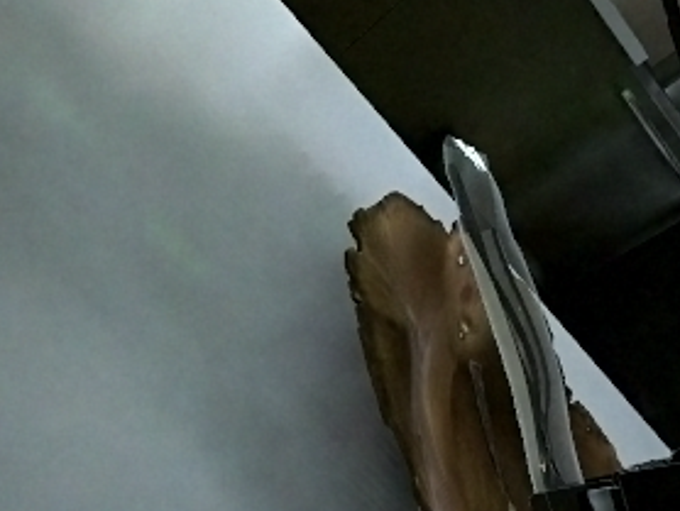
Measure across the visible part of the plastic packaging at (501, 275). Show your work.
Physical size: about 17.5 cm
Edges: (464, 144), (563, 486)
Size in pixels = sqrt((563 - 464)^2 + (486 - 144)^2) = 356 px
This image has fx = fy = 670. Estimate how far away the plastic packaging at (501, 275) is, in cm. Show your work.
Distance = focal length * physical size / size in pixels = 670 * 17.5 / 356 = 32.9 cm
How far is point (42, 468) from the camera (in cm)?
21.6
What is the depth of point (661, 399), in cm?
211.7
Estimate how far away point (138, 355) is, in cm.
26.7
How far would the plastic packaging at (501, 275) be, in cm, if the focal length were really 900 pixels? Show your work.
Distance = focal length * physical size / size in pixels = 900 * 17.5 / 356 = 44.2 cm
